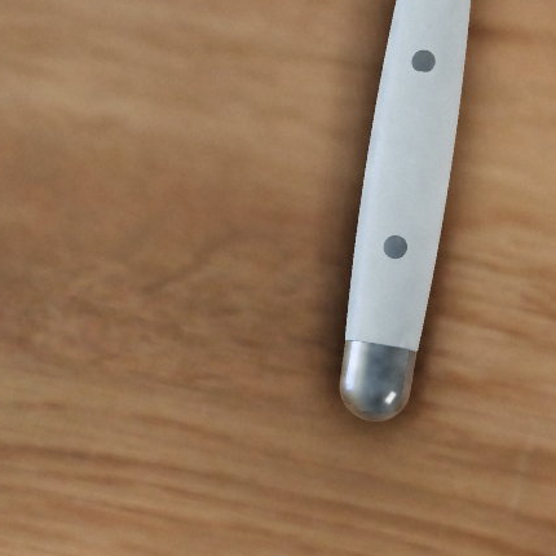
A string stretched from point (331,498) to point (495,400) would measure 4 centimeters.
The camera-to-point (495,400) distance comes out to 20 centimeters.
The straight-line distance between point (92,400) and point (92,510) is 2 centimeters.
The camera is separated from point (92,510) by 20 centimeters.
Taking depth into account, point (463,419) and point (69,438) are 8 centimeters apart.
